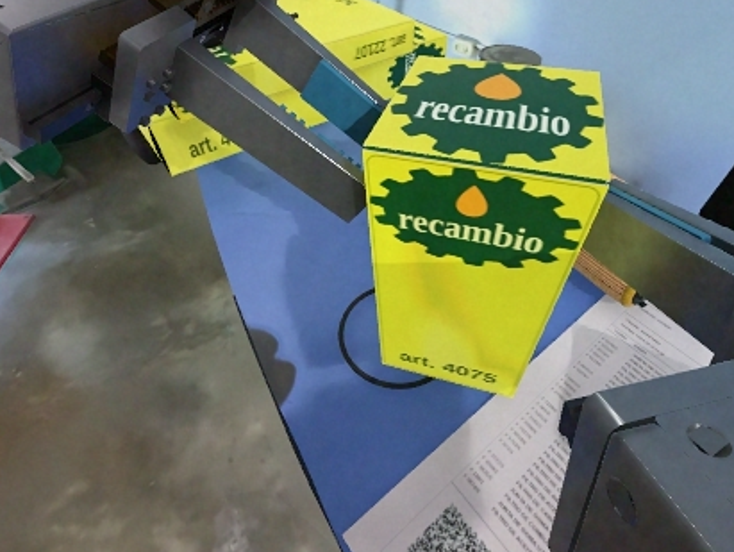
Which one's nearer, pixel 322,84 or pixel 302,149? pixel 302,149
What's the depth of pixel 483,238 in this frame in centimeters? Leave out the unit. 14
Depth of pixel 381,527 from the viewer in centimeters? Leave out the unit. 20
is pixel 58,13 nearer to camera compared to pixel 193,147 yes
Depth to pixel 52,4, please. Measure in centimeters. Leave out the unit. 10
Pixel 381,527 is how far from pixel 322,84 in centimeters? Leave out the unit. 21
